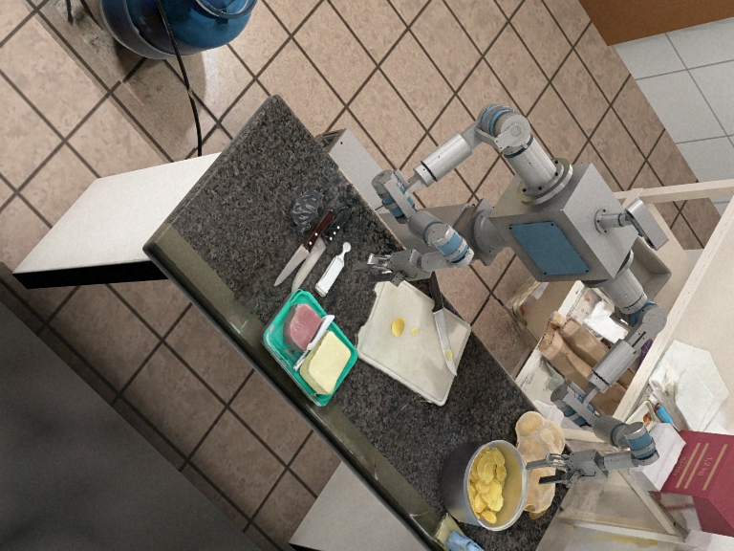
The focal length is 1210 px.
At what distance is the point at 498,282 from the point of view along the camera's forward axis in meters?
4.985

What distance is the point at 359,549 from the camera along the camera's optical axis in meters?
3.990

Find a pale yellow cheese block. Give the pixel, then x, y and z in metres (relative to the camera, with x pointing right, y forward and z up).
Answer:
[313,372], at (-0.137, 3.114, -0.250)

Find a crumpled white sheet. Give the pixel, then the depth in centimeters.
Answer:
[675,387], 383.8 centimeters

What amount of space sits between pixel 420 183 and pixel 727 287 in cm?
147.9

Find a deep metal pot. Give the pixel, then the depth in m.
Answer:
(508,515), 3.527 m

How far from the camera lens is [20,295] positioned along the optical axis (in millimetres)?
3674

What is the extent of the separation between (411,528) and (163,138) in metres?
1.533

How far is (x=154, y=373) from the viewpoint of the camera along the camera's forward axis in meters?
3.955

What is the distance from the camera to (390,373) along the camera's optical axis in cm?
338.0

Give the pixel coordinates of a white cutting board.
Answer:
(417, 360)

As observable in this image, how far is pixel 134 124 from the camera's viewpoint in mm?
3942

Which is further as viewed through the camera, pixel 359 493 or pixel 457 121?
pixel 457 121

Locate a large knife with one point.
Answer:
(436, 308)

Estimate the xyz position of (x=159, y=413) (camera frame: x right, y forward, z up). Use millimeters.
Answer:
(-681, 3960, -452)

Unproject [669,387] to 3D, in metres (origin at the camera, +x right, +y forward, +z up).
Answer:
(0.957, 3.823, -0.355)

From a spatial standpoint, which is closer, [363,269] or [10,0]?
[363,269]

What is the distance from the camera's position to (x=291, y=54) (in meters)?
4.356

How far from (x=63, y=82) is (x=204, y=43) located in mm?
483

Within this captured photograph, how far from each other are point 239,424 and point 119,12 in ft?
4.674

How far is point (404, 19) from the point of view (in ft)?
15.456
